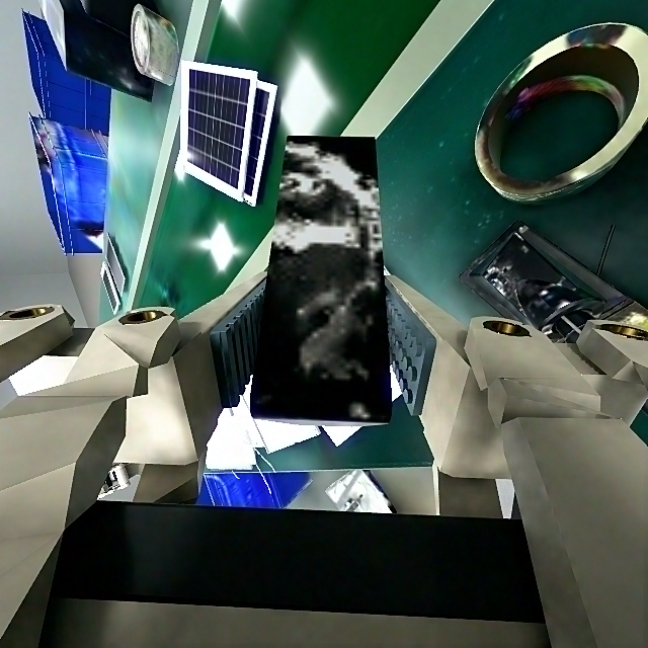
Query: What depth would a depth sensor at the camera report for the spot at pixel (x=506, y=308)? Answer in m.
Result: About 0.242 m.
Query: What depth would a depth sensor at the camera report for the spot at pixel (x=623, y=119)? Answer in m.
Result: About 0.176 m.
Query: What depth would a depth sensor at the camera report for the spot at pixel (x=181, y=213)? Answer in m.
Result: About 0.736 m.
